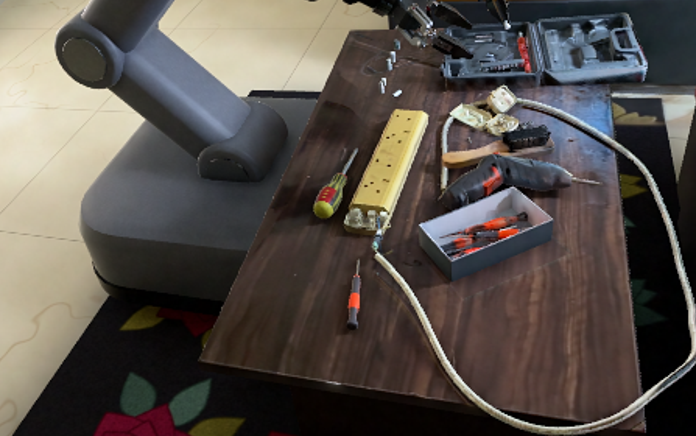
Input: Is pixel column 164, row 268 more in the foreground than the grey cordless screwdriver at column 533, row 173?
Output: No.
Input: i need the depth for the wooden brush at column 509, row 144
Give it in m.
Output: 1.138 m.
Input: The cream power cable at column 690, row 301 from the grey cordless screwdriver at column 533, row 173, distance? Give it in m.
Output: 0.262 m.
